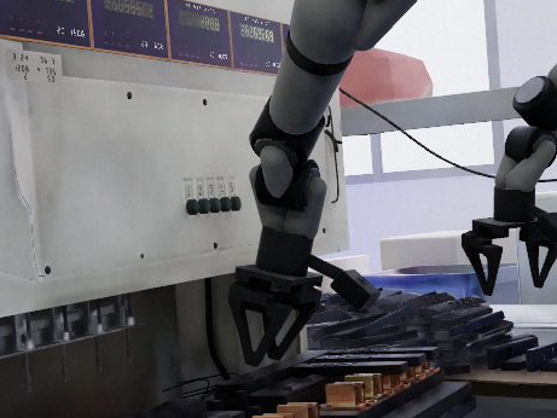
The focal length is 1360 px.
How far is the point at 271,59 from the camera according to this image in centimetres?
180.5

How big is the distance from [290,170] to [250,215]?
13.04 inches

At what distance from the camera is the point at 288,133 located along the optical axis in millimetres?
1360

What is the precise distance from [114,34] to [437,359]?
94.7 centimetres

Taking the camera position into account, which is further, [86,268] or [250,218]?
[250,218]

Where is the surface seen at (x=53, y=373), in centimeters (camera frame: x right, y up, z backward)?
(-30.0, -22.0, -182.0)

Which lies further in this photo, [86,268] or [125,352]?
[125,352]

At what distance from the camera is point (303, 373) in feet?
5.87

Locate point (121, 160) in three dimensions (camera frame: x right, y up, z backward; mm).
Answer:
(-163, 51, -1419)

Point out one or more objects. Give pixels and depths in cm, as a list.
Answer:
- black remote control [346,369]: 176.6 cm

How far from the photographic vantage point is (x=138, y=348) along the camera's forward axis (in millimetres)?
2037

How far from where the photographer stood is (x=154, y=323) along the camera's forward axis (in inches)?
82.21

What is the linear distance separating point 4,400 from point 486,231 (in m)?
0.68

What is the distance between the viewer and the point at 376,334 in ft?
7.11

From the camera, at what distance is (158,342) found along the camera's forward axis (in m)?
2.10

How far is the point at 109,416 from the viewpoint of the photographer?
1.95 metres

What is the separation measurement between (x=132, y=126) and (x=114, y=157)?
0.180 feet

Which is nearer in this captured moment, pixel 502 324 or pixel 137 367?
pixel 137 367
